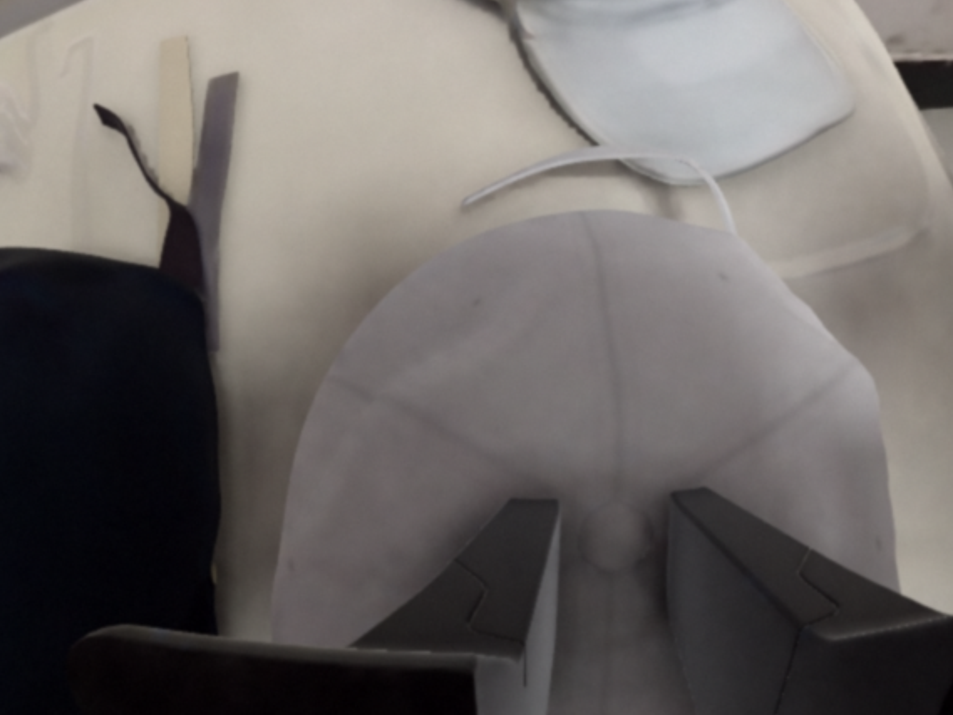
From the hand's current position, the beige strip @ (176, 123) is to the left.
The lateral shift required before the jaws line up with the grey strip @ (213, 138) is 0.165 metres to the left.
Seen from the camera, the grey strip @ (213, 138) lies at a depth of 0.297 metres.
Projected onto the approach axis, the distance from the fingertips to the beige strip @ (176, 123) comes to 0.233 metres.
